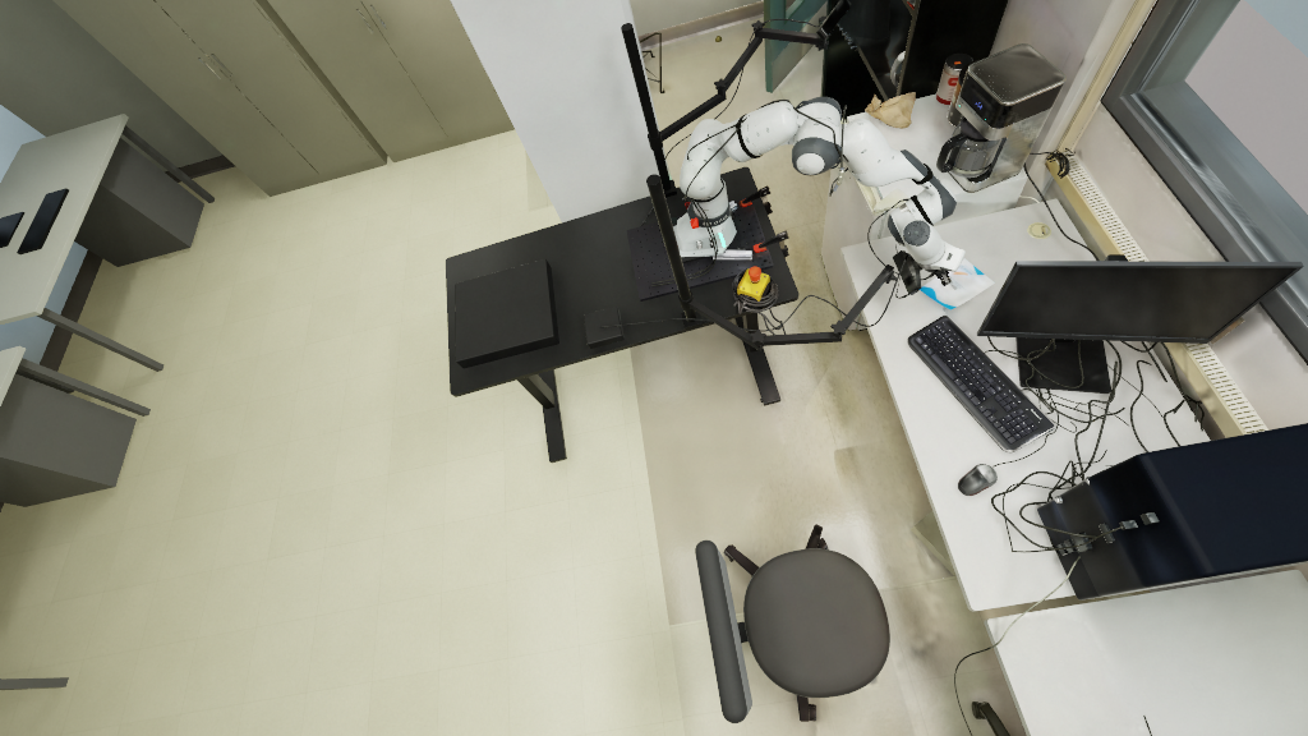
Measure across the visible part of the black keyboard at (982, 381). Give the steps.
True size ≈ 16.7 cm
Endpoints: (960, 404), (998, 366)
Apparent size = √((998 - 960)² + (404 - 366)²) = 54 px
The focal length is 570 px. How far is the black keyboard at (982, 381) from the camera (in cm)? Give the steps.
Depth = focal length · true size / apparent size = 570 · 16.7 / 54 = 176.3 cm
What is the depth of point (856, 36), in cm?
257.8
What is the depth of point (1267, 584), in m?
1.423
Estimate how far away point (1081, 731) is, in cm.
136.7
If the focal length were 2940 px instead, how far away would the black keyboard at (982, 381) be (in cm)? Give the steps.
Depth = focal length · true size / apparent size = 2940 · 16.7 / 54 = 909.2 cm
